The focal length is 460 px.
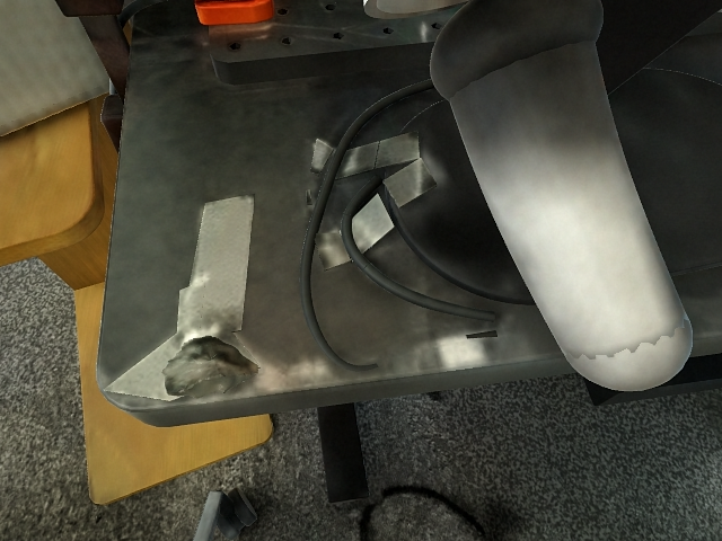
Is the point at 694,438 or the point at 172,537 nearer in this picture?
the point at 172,537

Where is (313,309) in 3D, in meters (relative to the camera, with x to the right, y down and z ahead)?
(-0.017, 0.014, 0.167)

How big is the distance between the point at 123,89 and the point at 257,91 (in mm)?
96

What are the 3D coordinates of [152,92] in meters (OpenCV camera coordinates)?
(-0.102, -0.087, 0.226)

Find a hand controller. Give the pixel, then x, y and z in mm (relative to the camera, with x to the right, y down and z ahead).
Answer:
(565, 255), at (52, -4, 118)

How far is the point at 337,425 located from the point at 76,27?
662 millimetres

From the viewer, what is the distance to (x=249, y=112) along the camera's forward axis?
0.722 feet

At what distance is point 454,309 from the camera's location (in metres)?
0.17

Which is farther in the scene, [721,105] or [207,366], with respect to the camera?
[721,105]

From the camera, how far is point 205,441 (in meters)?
0.83

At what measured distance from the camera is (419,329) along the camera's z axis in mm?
164

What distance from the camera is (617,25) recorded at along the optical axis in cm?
17.6

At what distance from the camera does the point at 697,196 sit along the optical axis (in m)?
0.19

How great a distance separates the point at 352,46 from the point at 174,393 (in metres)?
0.18

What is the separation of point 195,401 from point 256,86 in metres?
0.16

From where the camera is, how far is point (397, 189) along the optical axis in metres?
0.19

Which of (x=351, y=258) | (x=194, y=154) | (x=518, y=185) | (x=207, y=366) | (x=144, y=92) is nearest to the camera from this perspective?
(x=518, y=185)

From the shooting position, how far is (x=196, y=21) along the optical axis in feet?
0.84
